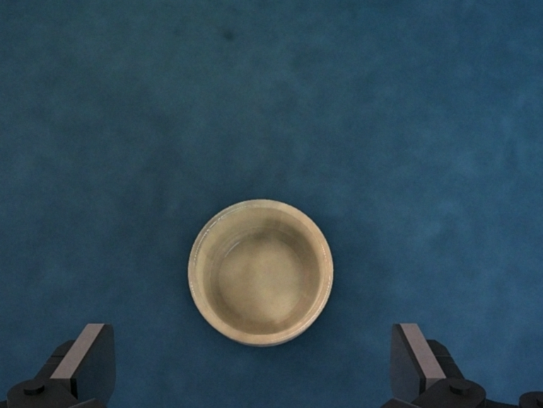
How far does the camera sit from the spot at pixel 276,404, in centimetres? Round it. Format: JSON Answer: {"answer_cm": 28}
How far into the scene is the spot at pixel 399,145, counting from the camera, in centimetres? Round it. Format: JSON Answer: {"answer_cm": 31}
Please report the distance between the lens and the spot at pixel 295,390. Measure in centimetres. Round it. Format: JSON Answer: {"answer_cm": 28}
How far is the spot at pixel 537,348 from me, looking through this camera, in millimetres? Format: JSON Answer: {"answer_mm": 285}
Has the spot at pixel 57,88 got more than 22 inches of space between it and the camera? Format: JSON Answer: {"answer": false}
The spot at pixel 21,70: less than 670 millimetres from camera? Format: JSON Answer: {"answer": true}
